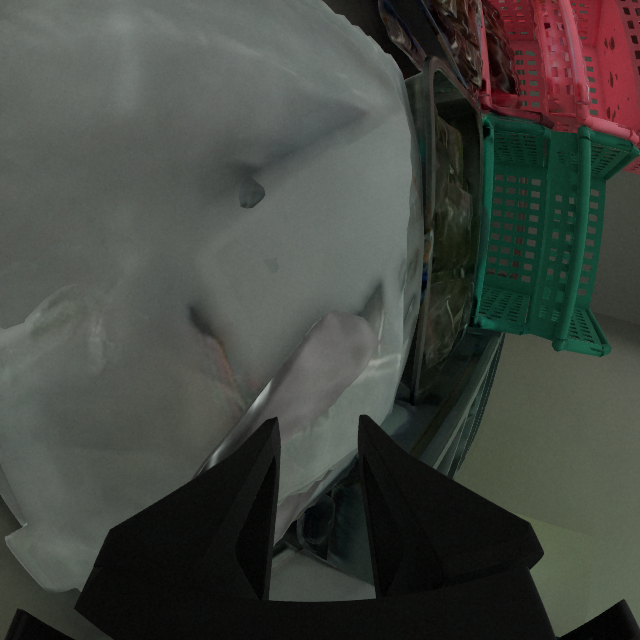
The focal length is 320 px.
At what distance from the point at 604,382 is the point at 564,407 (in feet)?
1.401

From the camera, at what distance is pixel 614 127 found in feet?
0.768

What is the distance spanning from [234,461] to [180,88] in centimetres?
10.0

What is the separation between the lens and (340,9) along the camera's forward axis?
0.145 m

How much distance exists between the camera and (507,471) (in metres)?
0.619

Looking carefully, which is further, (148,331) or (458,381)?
(458,381)

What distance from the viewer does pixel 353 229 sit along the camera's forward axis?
0.139 m

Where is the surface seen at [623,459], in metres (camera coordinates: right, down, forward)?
(0.873, 0.401, 0.563)

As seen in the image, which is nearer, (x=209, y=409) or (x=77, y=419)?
(x=77, y=419)

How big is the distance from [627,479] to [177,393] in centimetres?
102.8

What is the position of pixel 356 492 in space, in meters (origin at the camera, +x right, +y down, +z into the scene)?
(0.033, 0.158, 0.263)

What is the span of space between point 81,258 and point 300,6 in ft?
0.452

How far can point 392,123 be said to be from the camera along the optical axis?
0.149 m

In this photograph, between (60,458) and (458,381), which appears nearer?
(60,458)

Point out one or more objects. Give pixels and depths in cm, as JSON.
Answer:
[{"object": "pink basket", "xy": [558, 103], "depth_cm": 26.8}, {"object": "green basket", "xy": [508, 158], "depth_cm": 51.4}]

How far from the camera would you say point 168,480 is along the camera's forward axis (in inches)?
3.48

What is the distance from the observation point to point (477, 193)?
352 mm

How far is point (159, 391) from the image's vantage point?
0.287 ft
